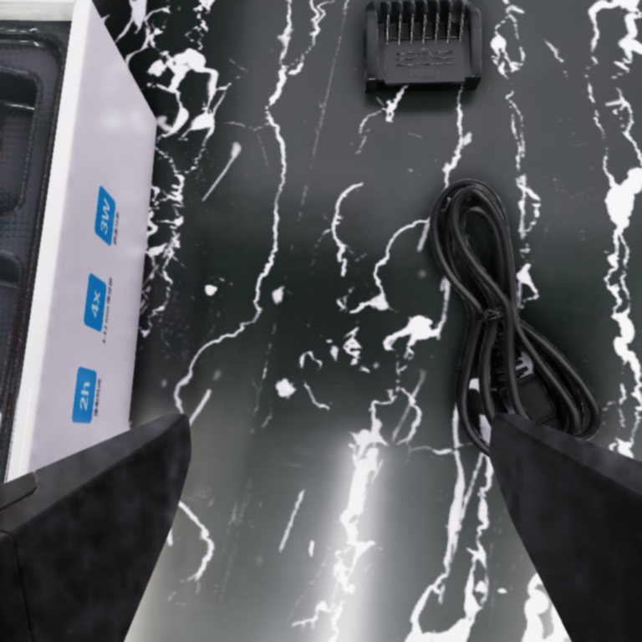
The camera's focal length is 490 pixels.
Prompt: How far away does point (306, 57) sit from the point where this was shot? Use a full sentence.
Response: Relative to the camera, point (306, 57) sits at a depth of 8.5 in.

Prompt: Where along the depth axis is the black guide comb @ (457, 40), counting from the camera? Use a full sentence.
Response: The image puts the black guide comb @ (457, 40) at a depth of 8.0 in.

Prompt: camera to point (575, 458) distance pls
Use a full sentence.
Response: In this image, the depth of point (575, 458) is roughly 2.9 in.

